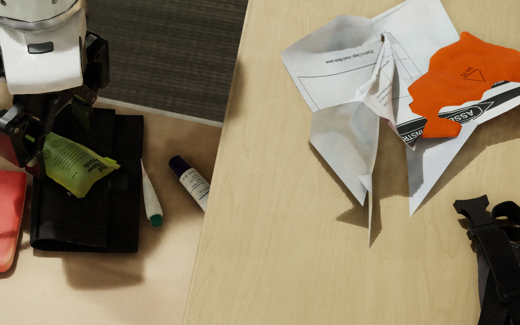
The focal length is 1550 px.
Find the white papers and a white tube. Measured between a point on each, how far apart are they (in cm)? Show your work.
White papers: at (329, 75), depth: about 145.5 cm
White tube: at (201, 187), depth: about 150.9 cm
Gap across the image: about 16.2 cm
Depth gap = 150.9 - 145.5 = 5.4 cm
Total distance = sqrt(gap across the image^2 + depth gap^2) = sqrt(16.2^2 + 5.4^2) = 17.1 cm
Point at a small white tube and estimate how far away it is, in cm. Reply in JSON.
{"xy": [150, 195], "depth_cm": 149.6}
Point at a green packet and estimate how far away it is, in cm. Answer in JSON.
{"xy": [57, 154], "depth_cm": 149.6}
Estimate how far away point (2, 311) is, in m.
1.432
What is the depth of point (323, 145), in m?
1.381
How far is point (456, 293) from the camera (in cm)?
140.0
